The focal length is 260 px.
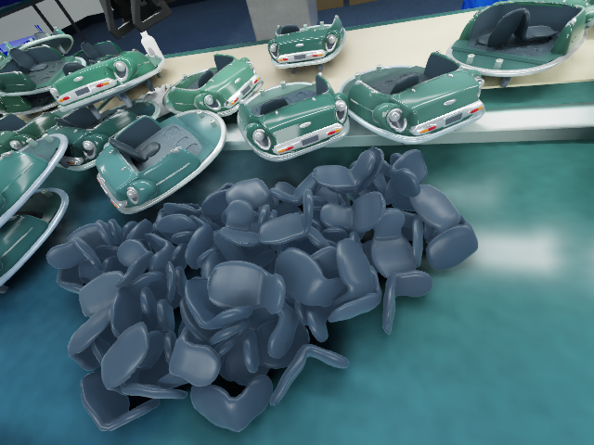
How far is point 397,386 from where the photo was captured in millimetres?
199

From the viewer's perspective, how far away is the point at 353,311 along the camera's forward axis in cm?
20.8

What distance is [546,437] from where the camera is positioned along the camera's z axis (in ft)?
0.553

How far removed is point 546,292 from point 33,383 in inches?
18.61

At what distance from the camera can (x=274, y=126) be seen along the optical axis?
1.009 ft

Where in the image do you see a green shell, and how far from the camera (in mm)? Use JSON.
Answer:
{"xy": [94, 80], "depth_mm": 369}

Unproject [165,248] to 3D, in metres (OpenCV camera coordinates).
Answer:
(-0.136, 0.027, 0.272)

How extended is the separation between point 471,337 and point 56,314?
42.1 centimetres

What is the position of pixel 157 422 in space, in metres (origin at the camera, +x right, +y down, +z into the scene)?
(-0.114, 0.163, 0.213)

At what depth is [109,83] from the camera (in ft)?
1.209

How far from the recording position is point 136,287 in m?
0.249

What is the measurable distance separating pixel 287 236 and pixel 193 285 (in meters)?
0.087

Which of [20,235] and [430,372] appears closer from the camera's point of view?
[430,372]

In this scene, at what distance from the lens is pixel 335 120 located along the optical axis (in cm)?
31.5

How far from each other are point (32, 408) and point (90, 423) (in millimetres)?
68

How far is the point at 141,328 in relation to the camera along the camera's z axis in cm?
20.7

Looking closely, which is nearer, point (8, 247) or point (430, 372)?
point (430, 372)

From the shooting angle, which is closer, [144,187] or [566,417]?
[566,417]
